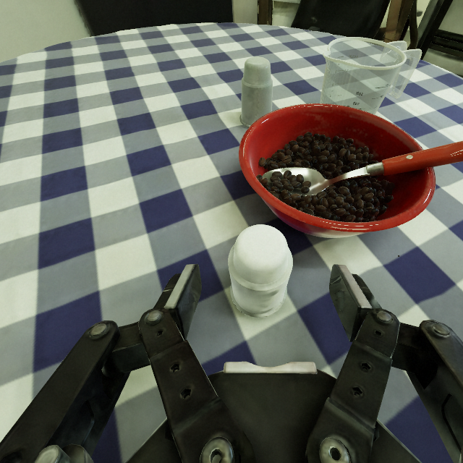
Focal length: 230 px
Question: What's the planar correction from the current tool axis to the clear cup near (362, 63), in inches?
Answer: Right 4.9 inches, up 5.8 inches

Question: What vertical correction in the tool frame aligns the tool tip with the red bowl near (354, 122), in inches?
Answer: Up 3.2 inches

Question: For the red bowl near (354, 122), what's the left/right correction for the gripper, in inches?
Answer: Right 3.7 inches

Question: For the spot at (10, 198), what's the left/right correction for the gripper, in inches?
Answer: Left 9.9 inches

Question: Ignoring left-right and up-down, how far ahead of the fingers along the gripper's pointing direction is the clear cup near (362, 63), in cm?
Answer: 22.7 centimetres

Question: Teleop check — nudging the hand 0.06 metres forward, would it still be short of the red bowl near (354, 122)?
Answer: Yes

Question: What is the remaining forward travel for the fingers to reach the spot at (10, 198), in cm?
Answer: 9.6 centimetres

